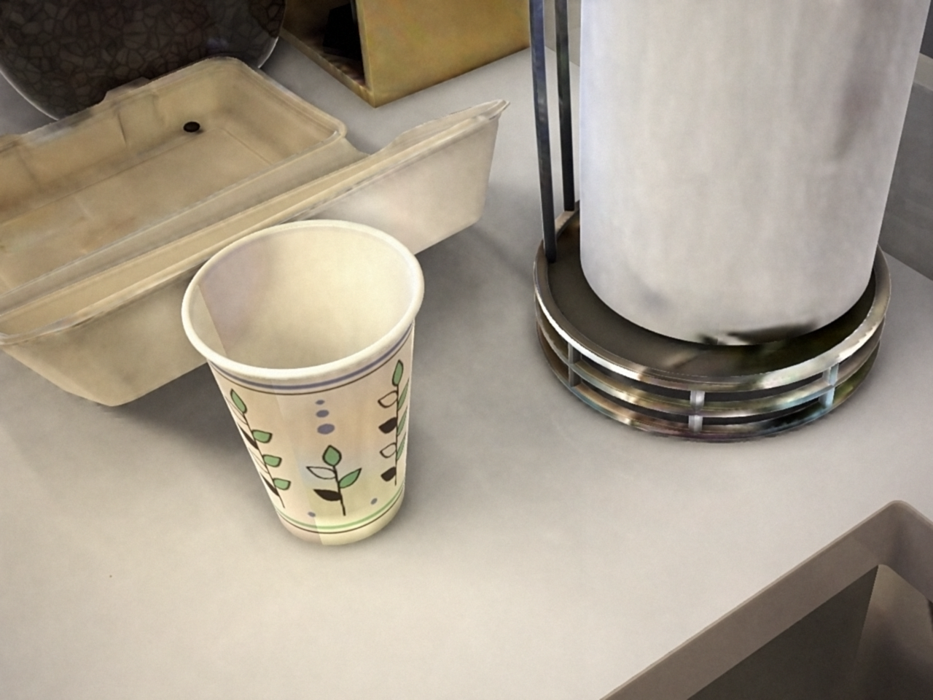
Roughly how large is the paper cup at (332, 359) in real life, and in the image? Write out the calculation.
Physical size ~ 12.5 cm
Edge pixels: (266, 228), (403, 497)
Size in the image = sqrt((403 - 266)**2 + (497 - 228)**2) = 302 px
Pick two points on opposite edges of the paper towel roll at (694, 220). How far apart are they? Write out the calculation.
Physical size ~ 15.0 cm
Edge pixels: (542, 220), (881, 220)
Size in the image = 881 - 542 = 339 px
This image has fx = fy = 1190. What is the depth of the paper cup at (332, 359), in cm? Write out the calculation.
Depth = focal length * physical size / size in the image = 1190 * 12.5 / 302 = 49.3 cm
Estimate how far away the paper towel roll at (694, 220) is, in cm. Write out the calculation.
Depth = focal length * physical size / size in the image = 1190 * 15.0 / 339 = 52.7 cm
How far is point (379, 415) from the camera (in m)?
0.447
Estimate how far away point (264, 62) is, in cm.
79.6
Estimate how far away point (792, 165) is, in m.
0.451
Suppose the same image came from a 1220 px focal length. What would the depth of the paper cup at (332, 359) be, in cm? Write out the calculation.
Depth = focal length * physical size / size in the image = 1220 * 12.5 / 302 = 50.5 cm
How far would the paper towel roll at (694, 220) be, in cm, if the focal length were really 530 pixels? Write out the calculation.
Depth = focal length * physical size / size in the image = 530 * 15.0 / 339 = 23.5 cm
